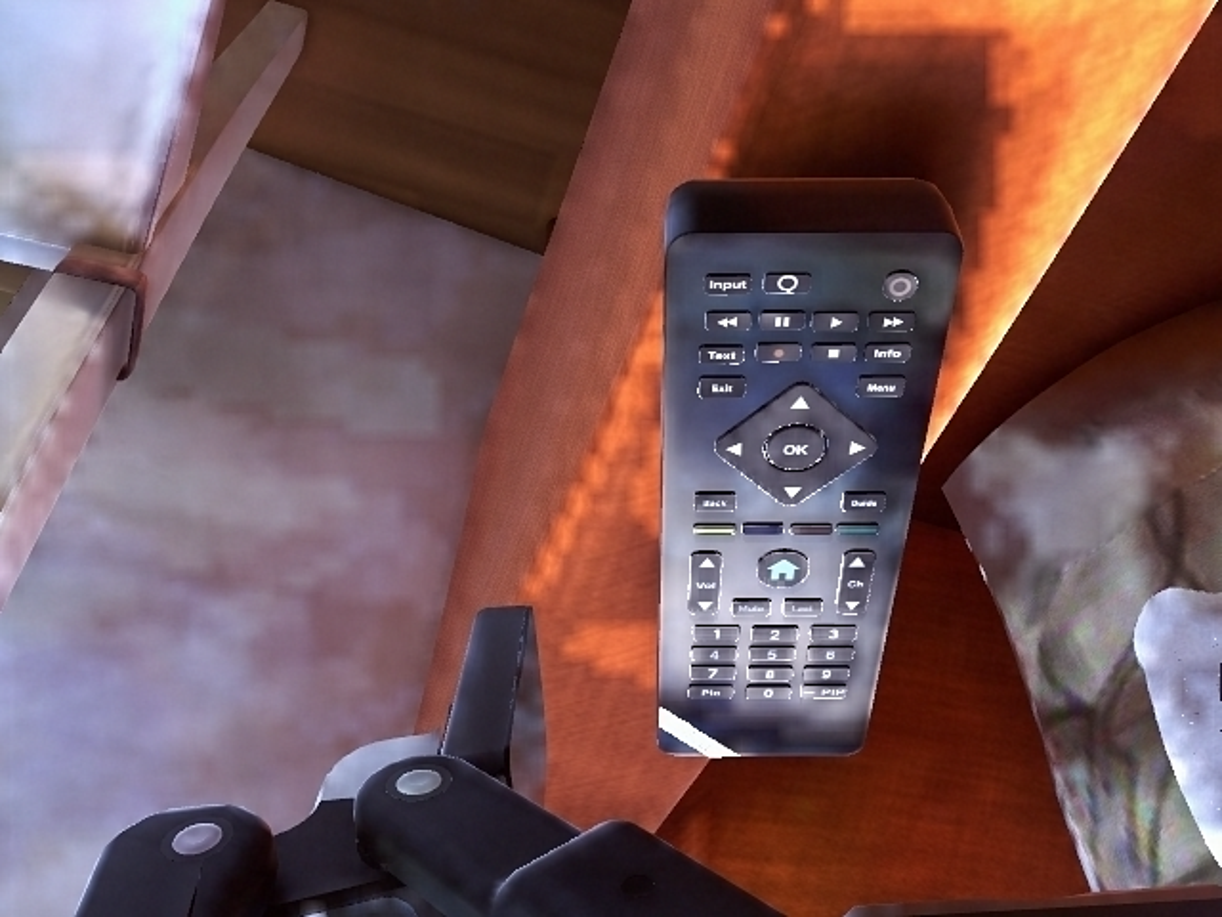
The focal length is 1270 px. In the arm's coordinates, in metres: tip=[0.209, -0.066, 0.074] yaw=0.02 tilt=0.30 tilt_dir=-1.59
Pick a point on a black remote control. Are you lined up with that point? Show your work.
Black remote control: pixel (852, 314)
Going straight down, the gripper lands at: (778, 312)
Offset right in the image ≈ 0.014 m
Offset up in the image ≈ -0.001 m
Image right, in the arm's axes = (cos(yaw), sin(yaw)) = (cos(0.02), sin(0.02)) = (1.000, 0.020)
Image up, in the arm's axes = (-sin(yaw), cos(yaw)) = (-0.020, 1.000)
Move = offset right × image right + offset up × image up = 0.014 × (1.000, 0.020) + (-0.001) × (-0.020, 1.000) = (0.014, -0.001) m
Target = tip + move = (0.209, -0.066) + (0.014, -0.001) = (0.223, -0.067) m
Length of the move = √(0.014² + (-0.001)²) = 0.014 m
Lined up (within 0.02 m)? 0.014 < 0.02, so yes
